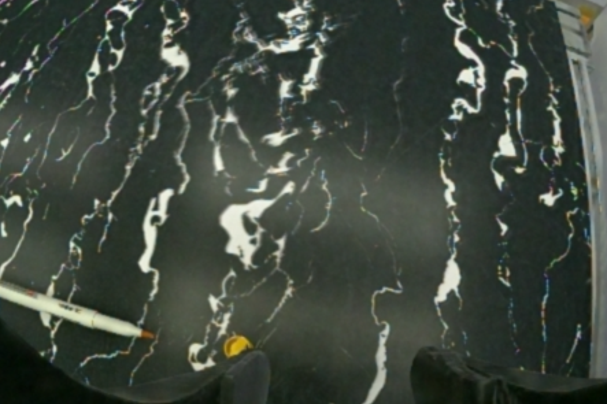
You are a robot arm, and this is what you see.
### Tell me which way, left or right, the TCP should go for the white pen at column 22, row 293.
Left.

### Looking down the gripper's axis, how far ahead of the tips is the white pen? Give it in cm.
Approx. 6.7 cm.

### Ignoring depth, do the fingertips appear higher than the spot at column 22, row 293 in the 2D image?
No.

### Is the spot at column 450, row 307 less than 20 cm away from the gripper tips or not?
Yes.

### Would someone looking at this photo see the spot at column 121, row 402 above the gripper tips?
No.

